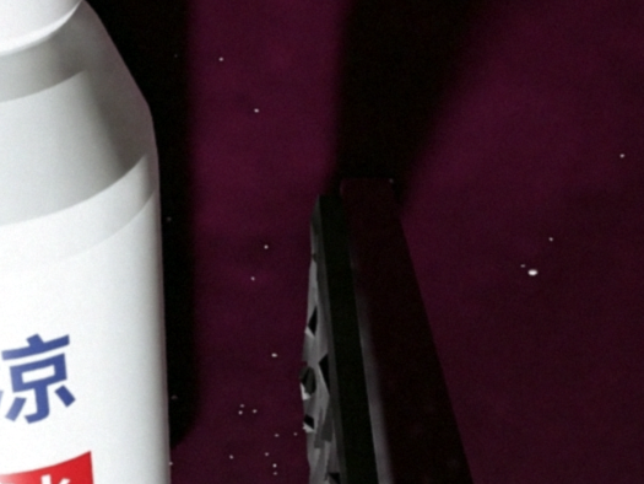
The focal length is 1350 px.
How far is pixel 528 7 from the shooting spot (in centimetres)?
11.8

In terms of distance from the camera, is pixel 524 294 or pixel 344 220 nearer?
pixel 344 220

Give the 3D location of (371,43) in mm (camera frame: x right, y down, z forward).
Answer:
(4, -17, 119)

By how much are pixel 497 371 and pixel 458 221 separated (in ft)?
0.066

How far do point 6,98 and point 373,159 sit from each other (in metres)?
0.043

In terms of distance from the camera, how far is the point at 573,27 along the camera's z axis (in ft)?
0.393

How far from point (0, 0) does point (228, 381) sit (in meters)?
0.061

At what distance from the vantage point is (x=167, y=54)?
119mm

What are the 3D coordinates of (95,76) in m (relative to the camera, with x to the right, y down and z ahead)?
(-0.017, -0.012, 0.099)

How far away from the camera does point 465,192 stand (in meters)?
0.129

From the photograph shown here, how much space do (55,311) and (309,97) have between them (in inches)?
1.33

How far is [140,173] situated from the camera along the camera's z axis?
10.3 cm

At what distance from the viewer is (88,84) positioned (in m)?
0.098

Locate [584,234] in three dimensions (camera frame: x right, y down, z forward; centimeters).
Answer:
(2.5, -0.1, 13.3)

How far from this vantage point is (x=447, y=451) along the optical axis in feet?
0.285

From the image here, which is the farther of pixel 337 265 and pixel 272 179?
pixel 272 179

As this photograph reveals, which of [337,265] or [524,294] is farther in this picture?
[524,294]

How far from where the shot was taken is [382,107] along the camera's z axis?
0.123m

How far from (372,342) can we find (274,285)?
0.040m

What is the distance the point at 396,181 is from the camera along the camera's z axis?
0.420ft

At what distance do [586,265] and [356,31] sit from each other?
0.035 metres
